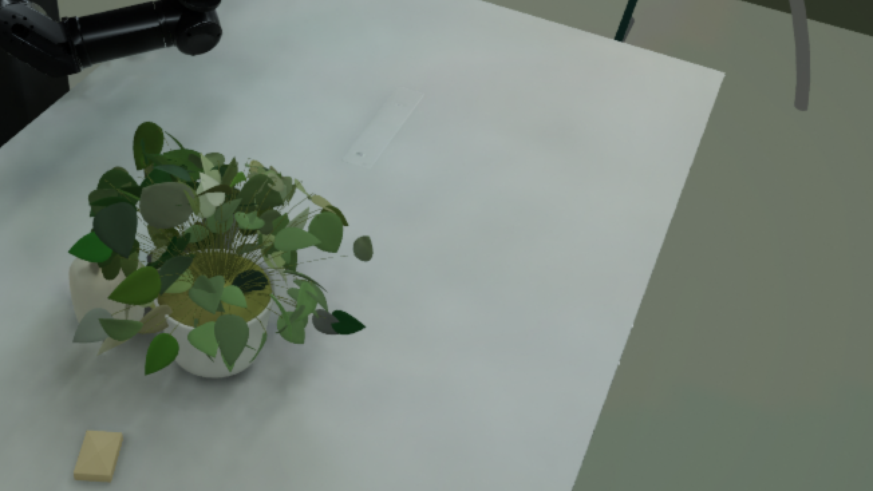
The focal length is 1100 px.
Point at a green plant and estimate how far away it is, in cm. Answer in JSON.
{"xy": [184, 280], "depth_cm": 161.8}
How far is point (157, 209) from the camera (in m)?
1.521
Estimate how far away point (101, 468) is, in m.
1.525
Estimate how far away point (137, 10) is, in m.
1.717
